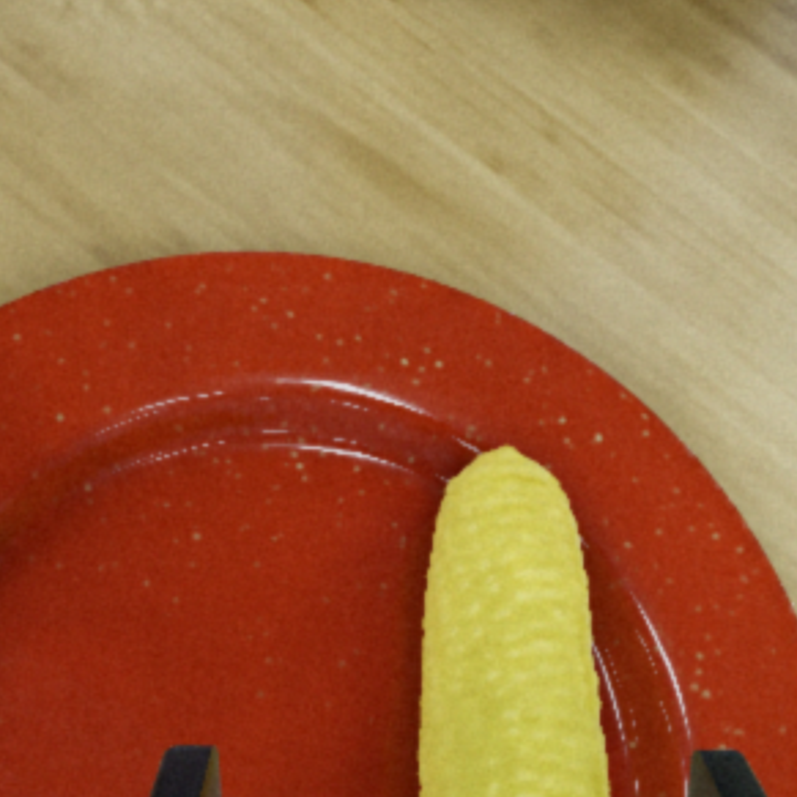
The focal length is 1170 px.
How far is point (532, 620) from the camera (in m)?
0.257
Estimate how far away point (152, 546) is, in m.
0.288
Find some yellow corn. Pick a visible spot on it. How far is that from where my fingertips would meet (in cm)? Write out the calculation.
Where the fingertips would meet: pixel (450, 779), depth ≈ 17.0 cm
Yellow corn: pixel (513, 587), depth ≈ 26.1 cm
Ahead = object depth - fingertip depth = 26.1 - 17.0 = 9.1 cm
Right of the fingertips ≈ 1.9 cm
Down from the fingertips ≈ -1.8 cm
Distance = √(ahead² + right² + down²) = √(9.1² + 1.9² + (-1.8)²) = 9.5 cm
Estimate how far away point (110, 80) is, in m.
0.345
